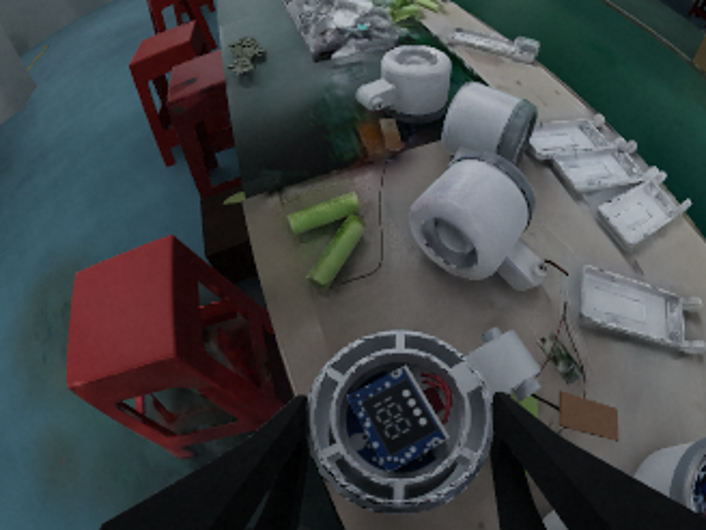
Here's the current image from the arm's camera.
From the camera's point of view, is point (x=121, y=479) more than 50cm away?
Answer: yes
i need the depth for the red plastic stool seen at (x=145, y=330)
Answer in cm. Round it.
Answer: 52
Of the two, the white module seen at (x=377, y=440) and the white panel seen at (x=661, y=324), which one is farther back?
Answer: white panel
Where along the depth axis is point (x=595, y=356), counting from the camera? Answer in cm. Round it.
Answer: 19
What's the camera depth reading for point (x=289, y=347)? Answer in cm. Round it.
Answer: 21
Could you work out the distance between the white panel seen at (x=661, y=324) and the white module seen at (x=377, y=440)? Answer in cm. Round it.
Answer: 22
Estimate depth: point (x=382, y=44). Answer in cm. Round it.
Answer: 40
